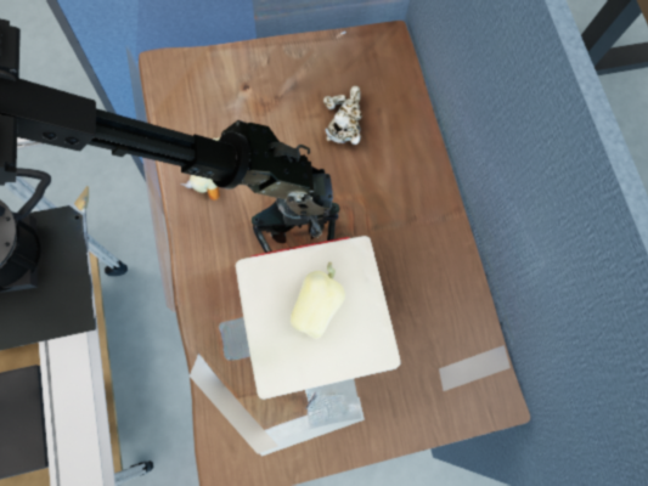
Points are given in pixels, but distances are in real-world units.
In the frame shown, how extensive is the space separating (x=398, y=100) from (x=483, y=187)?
19.6cm

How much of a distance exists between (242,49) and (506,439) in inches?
26.60

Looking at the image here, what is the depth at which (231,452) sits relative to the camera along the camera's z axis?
2.055ft

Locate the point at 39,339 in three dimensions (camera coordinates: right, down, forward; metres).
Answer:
(-0.332, 0.113, 0.641)

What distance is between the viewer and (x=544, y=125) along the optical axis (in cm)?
50.7

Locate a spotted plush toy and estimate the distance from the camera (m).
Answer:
(341, 130), 0.718 m

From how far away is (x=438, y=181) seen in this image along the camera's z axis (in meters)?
0.741

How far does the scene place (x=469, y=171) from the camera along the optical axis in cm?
69.9

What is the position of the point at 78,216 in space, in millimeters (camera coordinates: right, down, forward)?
(-308, -33, 687)

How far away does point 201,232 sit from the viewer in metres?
0.701

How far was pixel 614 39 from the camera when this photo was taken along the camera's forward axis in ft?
4.887

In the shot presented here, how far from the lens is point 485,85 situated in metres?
0.608

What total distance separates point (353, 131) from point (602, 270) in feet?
1.231

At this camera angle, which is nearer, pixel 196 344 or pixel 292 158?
pixel 292 158

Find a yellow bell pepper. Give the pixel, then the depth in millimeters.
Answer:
[321,290], 537 millimeters

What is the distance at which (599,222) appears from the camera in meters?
0.452

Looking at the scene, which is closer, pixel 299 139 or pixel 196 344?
pixel 196 344

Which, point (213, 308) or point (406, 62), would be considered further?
point (406, 62)

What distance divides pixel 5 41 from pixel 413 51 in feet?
1.930
